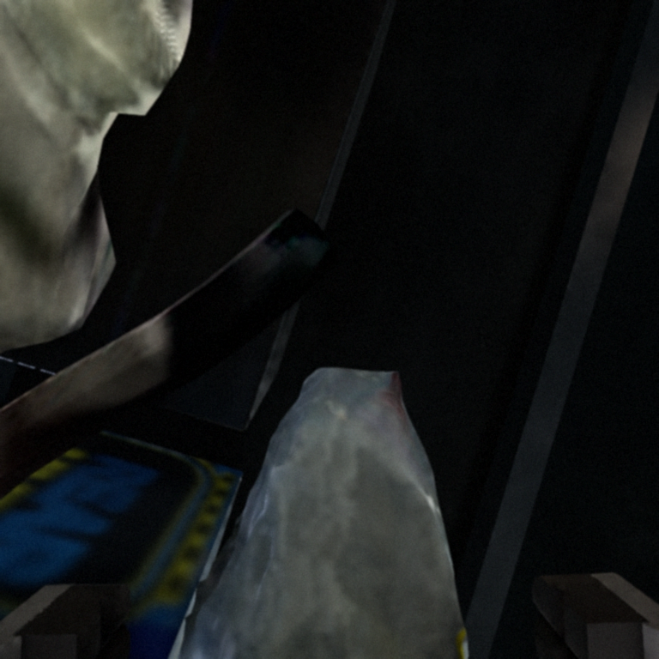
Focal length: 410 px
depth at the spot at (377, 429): 103 mm.
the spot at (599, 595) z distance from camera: 71 mm.
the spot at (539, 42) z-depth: 286 mm.
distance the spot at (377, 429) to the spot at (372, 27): 96 mm.
